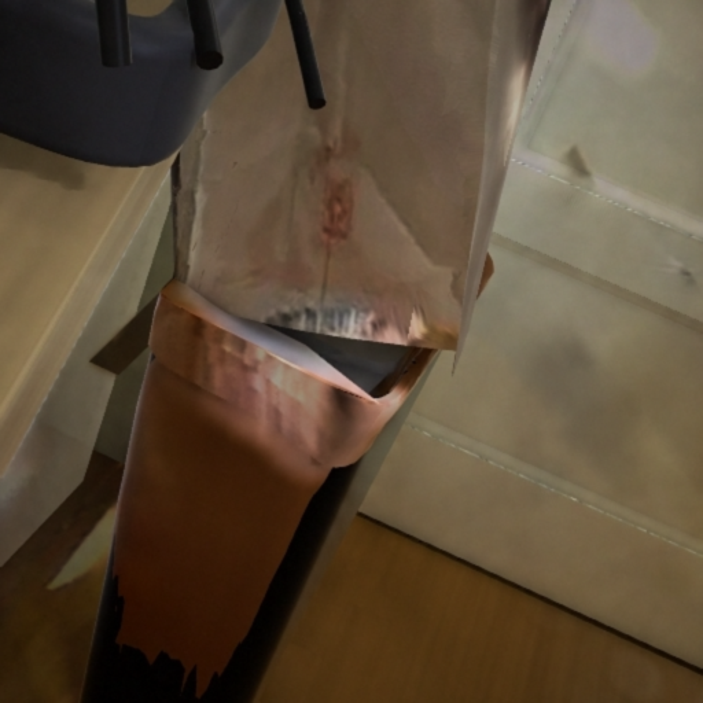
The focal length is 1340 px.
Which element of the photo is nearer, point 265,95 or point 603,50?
point 265,95

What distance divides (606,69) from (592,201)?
0.14 meters

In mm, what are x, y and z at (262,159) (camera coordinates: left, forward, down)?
(61, 926, -133)

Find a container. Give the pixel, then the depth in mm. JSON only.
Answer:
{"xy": [235, 463], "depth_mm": 982}

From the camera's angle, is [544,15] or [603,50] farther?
[603,50]

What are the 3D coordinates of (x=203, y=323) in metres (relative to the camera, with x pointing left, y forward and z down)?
(0.103, 0.934, -0.020)

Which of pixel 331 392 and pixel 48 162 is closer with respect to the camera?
pixel 48 162

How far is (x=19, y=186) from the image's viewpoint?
355 mm

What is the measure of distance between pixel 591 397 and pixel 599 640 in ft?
1.07

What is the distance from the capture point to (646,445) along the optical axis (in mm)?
1579

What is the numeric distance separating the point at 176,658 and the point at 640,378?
2.241 ft

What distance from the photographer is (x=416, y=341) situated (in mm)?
909

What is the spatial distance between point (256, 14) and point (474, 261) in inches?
20.53

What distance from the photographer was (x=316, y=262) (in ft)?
3.01

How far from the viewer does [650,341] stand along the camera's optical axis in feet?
4.99

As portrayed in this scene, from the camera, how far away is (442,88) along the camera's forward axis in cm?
88.6

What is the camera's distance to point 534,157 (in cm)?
145.9

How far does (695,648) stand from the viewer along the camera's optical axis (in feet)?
5.50
